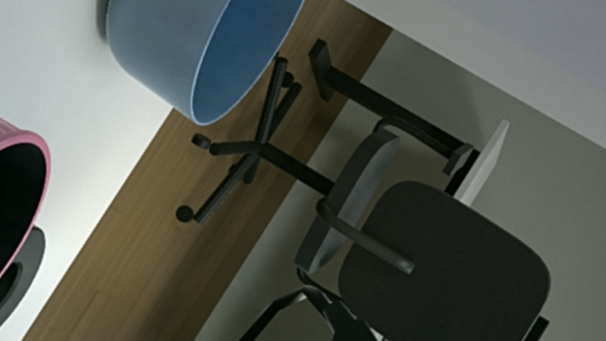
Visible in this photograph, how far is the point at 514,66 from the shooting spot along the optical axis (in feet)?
3.123

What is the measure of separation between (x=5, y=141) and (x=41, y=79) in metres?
0.138

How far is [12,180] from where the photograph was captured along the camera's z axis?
431 millimetres

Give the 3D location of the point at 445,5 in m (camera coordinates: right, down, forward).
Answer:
(0.110, -0.128, 0.914)

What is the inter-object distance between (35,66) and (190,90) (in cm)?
6.8

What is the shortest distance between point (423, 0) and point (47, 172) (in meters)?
0.562

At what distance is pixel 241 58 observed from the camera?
1.956ft

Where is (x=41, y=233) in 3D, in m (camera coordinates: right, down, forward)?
(-0.120, 0.029, 0.530)

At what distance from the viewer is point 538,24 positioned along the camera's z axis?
0.650 metres

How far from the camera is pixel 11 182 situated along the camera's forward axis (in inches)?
17.01

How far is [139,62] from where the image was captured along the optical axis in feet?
1.712

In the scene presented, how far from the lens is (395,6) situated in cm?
98.9

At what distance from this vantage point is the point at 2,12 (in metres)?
0.447
